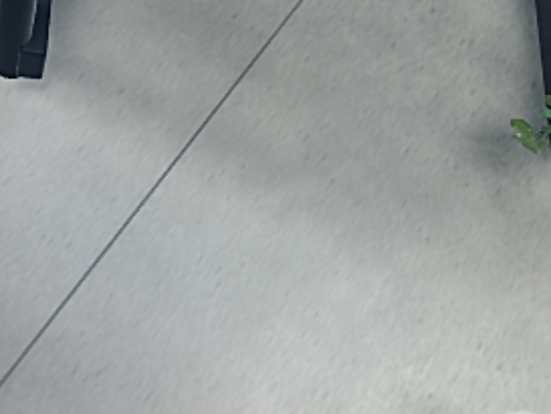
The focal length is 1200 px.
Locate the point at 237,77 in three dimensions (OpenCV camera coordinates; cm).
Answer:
(-3.4, -11.4, 106.7)

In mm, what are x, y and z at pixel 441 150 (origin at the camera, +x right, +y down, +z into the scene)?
(151, -52, 1088)

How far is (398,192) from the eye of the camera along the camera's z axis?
106.0cm

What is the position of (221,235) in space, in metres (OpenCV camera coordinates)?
(-0.044, 0.023, 1.006)

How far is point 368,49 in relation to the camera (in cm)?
111.2

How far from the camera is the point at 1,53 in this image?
0.982 metres

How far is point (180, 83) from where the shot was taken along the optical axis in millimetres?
1052

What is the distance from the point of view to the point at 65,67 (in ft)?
3.389

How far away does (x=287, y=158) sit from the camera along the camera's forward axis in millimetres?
1048

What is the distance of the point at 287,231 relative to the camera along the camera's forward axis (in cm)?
102.2

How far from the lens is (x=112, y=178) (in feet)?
3.293

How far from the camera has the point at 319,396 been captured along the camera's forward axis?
97.2 centimetres
